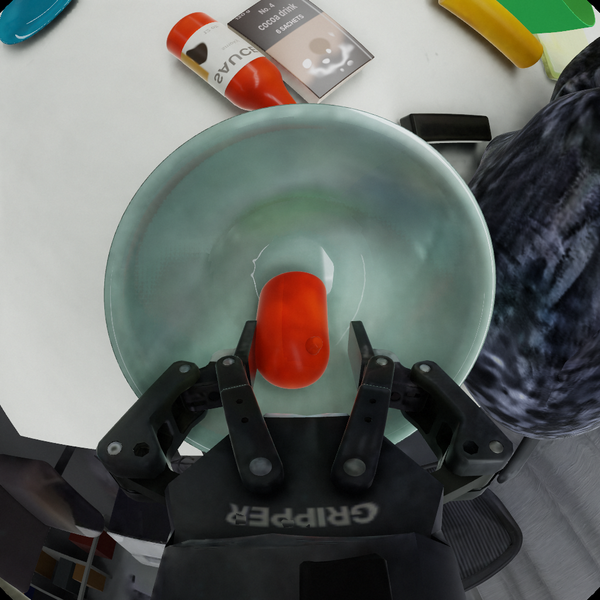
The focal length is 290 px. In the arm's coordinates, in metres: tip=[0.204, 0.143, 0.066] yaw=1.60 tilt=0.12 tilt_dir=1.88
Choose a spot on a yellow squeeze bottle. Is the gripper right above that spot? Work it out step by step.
Yellow squeeze bottle: pixel (487, 34)
Going straight down, the gripper lands at: (298, 311)
Error right in the picture ≈ 0.144 m
Error up in the picture ≈ 0.224 m
Picture right, in the arm's axes = (cos(yaw), sin(yaw)) = (cos(1.60), sin(1.60)) = (-0.029, 1.000)
Picture up, in the arm's axes = (-sin(yaw), cos(yaw)) = (-1.000, -0.029)
Move = error right × picture right + error up × picture up = 0.144 × (-0.029, 1.000) + 0.224 × (-1.000, -0.029) = (-0.228, 0.138) m
Target = tip + move = (0.204, 0.143) + (-0.228, 0.138) = (-0.024, 0.281) m
Distance to move = √((-0.228)² + 0.138²) = 0.267 m
Lined up (within 0.02 m)? 0.267 ≥ 0.02, so no
